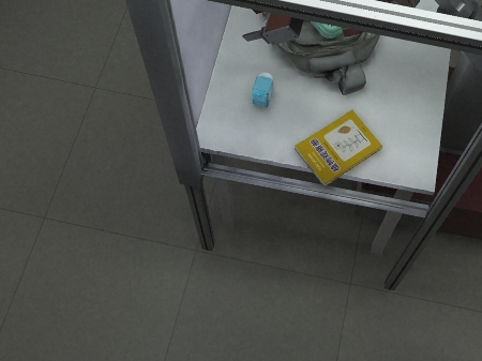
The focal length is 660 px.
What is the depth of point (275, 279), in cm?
250.2
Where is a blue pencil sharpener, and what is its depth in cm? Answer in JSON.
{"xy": [266, 85], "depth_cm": 189.1}
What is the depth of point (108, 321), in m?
2.408
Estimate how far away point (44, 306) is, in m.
2.418
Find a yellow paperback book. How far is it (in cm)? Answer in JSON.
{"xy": [326, 155], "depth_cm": 187.9}
